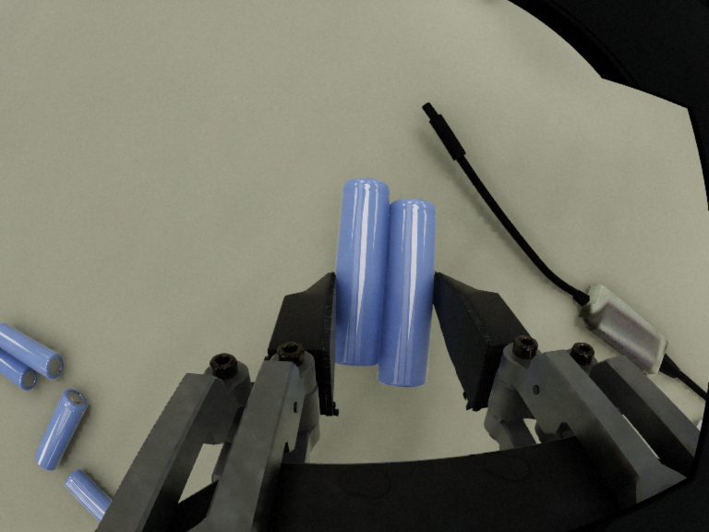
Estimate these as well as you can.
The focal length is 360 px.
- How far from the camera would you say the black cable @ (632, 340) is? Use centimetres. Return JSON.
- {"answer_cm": 17.4}
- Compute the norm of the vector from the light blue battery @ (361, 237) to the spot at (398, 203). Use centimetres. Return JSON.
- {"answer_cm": 1.9}
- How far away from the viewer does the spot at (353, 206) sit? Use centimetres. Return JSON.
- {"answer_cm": 12.4}
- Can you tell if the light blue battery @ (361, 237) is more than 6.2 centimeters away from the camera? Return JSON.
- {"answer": true}
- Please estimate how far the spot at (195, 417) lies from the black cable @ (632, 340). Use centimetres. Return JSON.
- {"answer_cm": 23.4}
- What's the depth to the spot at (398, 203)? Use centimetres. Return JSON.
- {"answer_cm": 12.6}
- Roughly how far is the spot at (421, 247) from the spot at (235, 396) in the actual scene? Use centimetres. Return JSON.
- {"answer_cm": 8.1}
